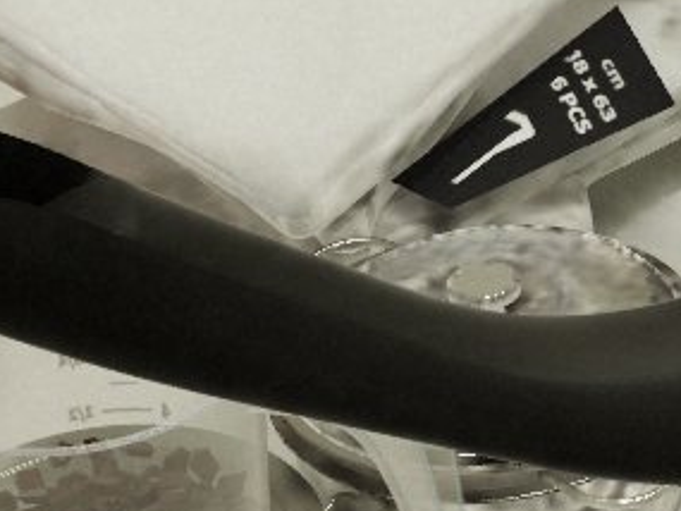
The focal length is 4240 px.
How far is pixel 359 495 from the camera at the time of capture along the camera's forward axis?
3.102 feet

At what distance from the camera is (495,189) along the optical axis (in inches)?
41.15

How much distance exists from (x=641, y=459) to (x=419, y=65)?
42.9 cm

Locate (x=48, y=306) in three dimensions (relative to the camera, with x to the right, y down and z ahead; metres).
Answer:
(-0.040, 0.007, 0.583)

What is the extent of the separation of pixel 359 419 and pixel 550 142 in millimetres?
433

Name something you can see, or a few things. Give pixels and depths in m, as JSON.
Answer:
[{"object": "round metal container", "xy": [495, 476], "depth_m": 0.923}]

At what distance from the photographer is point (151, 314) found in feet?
1.926

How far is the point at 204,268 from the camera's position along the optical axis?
1.935ft

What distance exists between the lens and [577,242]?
3.221 feet

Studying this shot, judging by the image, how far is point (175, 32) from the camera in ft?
3.491

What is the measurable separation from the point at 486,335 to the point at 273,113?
429 mm

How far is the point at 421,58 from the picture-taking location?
103.8 centimetres

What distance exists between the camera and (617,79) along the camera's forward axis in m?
1.048

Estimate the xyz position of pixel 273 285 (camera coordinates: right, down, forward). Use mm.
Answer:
(-9, 4, 595)

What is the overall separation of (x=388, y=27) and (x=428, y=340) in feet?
1.471
